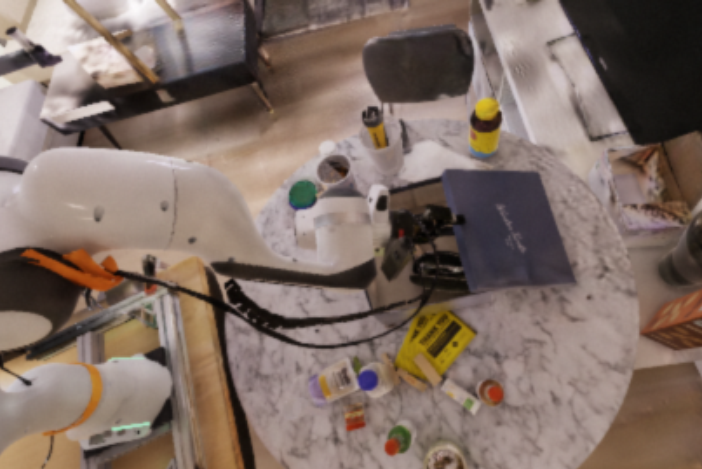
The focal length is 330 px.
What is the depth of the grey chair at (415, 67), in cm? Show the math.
Actual size ≈ 43.0 cm
Opposite edges: (362, 63), (473, 73)
Apparent size = √((473 - 362)² + (73 - 63)²) = 111 px
Distance = focal length × actual size / apparent size = 330 × 43.0 / 111 = 127.8 cm
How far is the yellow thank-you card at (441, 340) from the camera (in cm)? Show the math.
Actual size ≈ 12.3 cm
Opposite edges: (426, 358), (461, 319)
Apparent size = √((461 - 426)² + (358 - 319)²) = 52 px
Distance = focal length × actual size / apparent size = 330 × 12.3 / 52 = 78.1 cm
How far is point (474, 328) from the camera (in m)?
0.80
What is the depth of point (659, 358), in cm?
83.4
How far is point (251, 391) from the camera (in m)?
0.82
